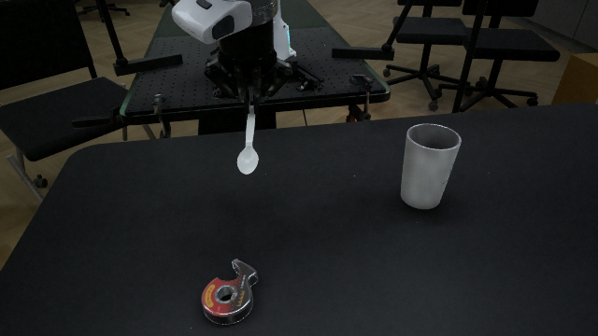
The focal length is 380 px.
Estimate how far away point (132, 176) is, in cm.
75.0
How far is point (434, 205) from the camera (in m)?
0.664
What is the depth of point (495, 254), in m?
0.581
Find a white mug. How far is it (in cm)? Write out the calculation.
Pixel: (424, 170)
Edges: (411, 206), (438, 125)
Span in pixels = √((438 - 411)² + (206 - 125)²) = 85 px
Real span ≈ 14.6 cm
Depth = focal length · real span / span in pixels = 380 · 14.6 / 85 = 65.3 cm
